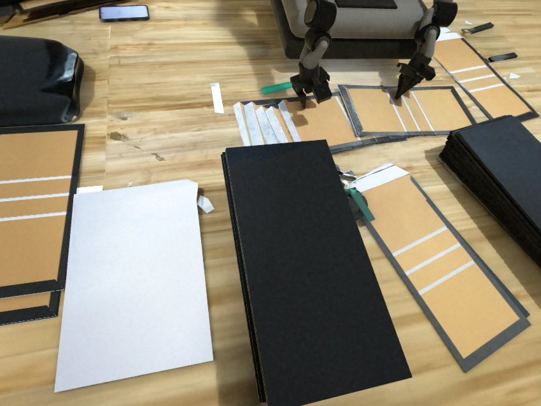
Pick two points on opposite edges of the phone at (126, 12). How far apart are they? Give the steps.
Physical size ~ 17.5 cm
Opposite edges: (98, 14), (148, 12)
Apparent size = sqrt((148 - 98)**2 + (14 - 12)**2) = 50 px
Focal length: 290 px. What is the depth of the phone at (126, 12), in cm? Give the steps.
Distance = focal length * physical size / apparent size = 290 * 17.5 / 50 = 101.5 cm
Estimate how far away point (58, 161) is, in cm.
75.6
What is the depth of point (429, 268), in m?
0.728
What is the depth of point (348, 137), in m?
0.888
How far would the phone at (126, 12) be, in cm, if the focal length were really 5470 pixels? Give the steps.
Distance = focal length * physical size / apparent size = 5470 * 17.5 / 50 = 1914.5 cm
